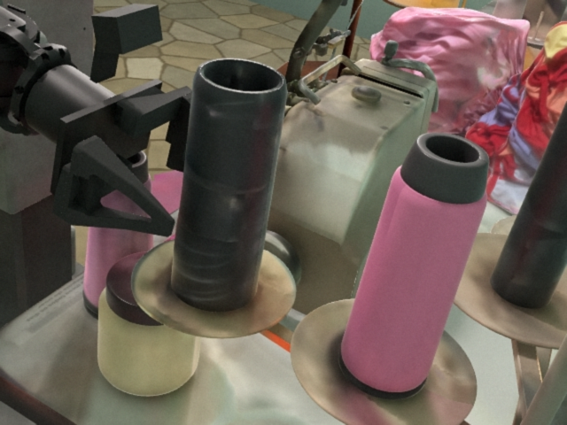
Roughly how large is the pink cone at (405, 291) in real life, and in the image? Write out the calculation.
Actual size ≈ 17.4 cm
Opposite edges: (371, 395), (458, 135)
Size in the image = √((458 − 371)² + (395 − 135)²) = 274 px
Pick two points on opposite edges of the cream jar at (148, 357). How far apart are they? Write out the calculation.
Actual size ≈ 9.2 cm
Opposite edges: (98, 331), (189, 378)
Size in the image = √((189 − 98)² + (378 − 331)²) = 102 px
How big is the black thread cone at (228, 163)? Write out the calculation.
Actual size ≈ 18.0 cm
Opposite edges: (208, 310), (244, 59)
Size in the image = √((244 − 208)² + (310 − 59)²) = 254 px
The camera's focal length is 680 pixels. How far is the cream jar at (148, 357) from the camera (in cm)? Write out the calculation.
Distance from the camera = focal length × actual size ÷ size in the image = 680 × 9.2 ÷ 102 = 61.3 cm
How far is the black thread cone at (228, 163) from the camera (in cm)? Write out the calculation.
Distance from the camera = focal length × actual size ÷ size in the image = 680 × 18.0 ÷ 254 = 48.2 cm
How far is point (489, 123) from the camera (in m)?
1.101
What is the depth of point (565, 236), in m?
0.440
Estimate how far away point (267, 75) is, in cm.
45.4
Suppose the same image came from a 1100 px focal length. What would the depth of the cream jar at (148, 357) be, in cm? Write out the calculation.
Distance from the camera = focal length × actual size ÷ size in the image = 1100 × 9.2 ÷ 102 = 99.2 cm
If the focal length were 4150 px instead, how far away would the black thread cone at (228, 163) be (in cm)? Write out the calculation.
Distance from the camera = focal length × actual size ÷ size in the image = 4150 × 18.0 ÷ 254 = 294.1 cm
